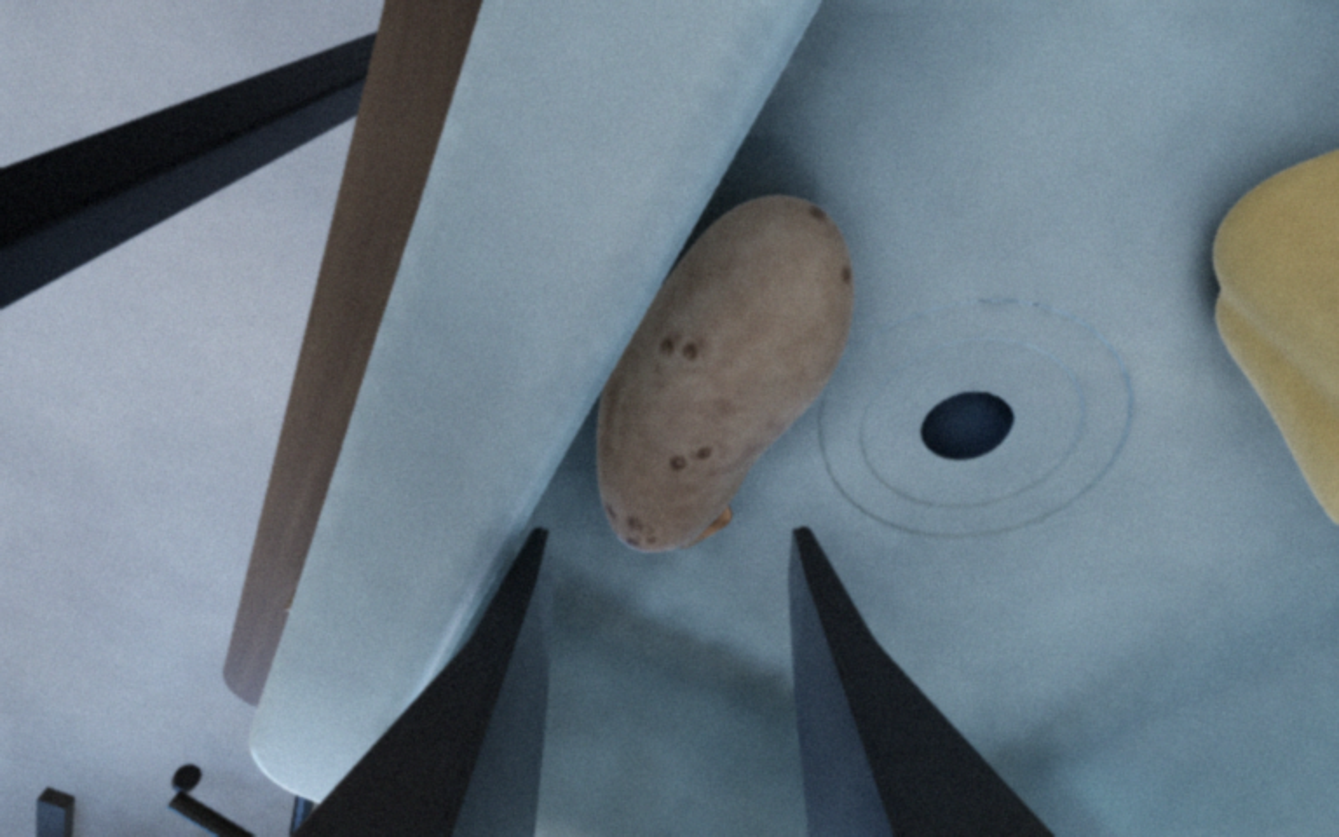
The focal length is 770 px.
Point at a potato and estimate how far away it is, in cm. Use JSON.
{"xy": [717, 389], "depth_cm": 11.9}
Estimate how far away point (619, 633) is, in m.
0.201
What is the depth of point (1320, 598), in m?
0.162
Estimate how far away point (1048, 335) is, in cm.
14.5
